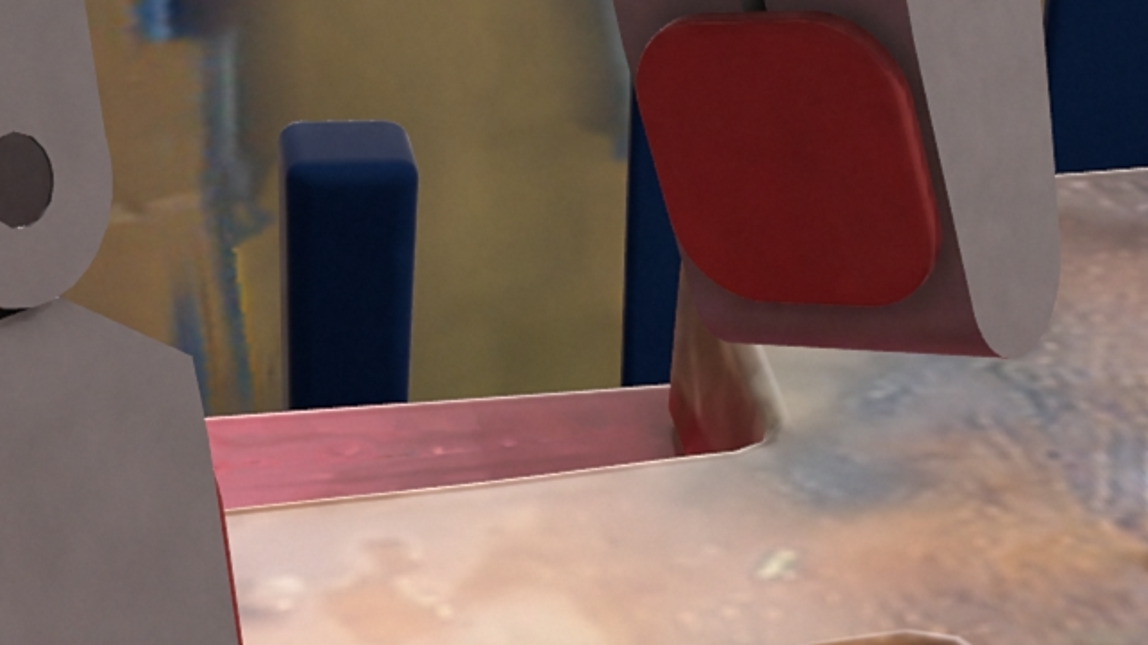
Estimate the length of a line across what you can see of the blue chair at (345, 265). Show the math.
True span ~ 4.7 cm
Edges: (279, 266), (414, 264)
Apparent span = sqrt((414 - 279)**2 + (266 - 264)**2) = 135 px
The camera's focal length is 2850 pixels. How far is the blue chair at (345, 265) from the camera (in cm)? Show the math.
Distance from the camera = focal length * true span / apparent span = 2850 * 4.7 / 135 = 99.2 cm
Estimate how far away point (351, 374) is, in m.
0.962
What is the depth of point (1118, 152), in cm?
105.1
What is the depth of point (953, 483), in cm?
38.0
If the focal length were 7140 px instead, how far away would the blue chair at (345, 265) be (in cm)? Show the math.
Distance from the camera = focal length * true span / apparent span = 7140 * 4.7 / 135 = 248.6 cm
